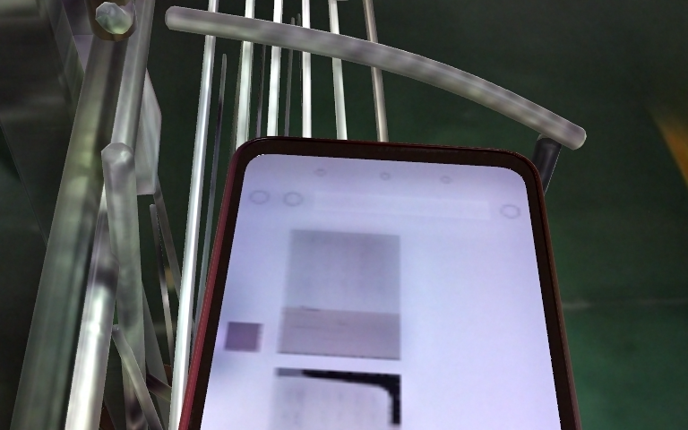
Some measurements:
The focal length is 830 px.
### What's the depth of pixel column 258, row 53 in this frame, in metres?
1.771 m.

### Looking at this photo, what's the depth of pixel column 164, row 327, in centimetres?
129.8 cm.

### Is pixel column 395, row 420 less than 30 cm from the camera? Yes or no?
Yes.

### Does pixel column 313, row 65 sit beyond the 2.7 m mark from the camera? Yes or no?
No.

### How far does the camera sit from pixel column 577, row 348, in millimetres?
1292 mm.

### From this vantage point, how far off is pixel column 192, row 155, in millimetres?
1557 mm.

